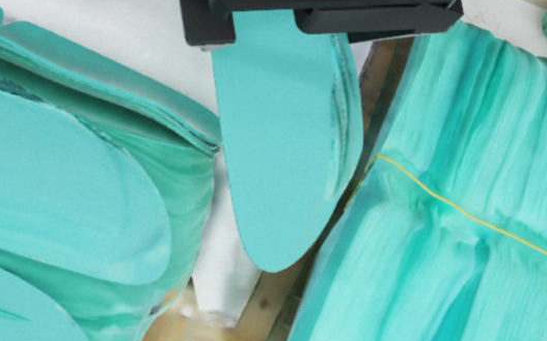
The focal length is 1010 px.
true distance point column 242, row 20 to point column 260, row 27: 1 centimeter
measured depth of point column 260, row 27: 49 centimeters
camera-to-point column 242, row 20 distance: 49 centimeters
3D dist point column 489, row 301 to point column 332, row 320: 8 centimeters
